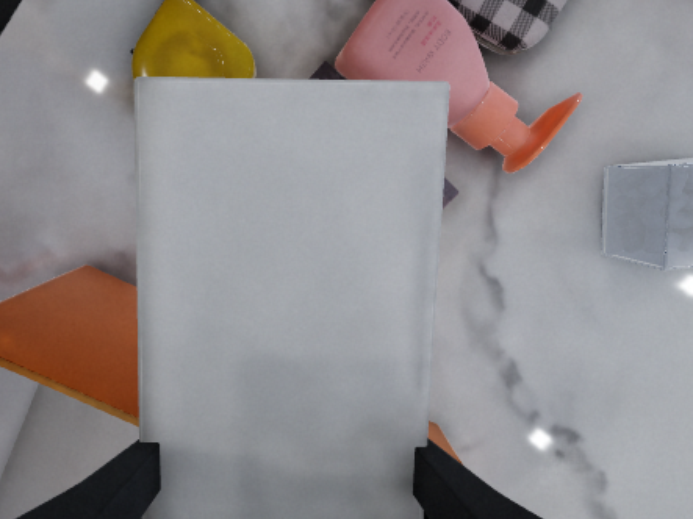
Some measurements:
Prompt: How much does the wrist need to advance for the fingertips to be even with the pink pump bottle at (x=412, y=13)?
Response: 0.129 m more.

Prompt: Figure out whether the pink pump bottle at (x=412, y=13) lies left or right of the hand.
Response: I'd say right.

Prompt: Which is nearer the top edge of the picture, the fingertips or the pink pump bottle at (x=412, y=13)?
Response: The pink pump bottle at (x=412, y=13) is closer to the top edge than the fingertips.

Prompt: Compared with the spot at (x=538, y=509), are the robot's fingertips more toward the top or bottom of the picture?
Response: The robot's fingertips are closer to the top edge than the spot at (x=538, y=509).

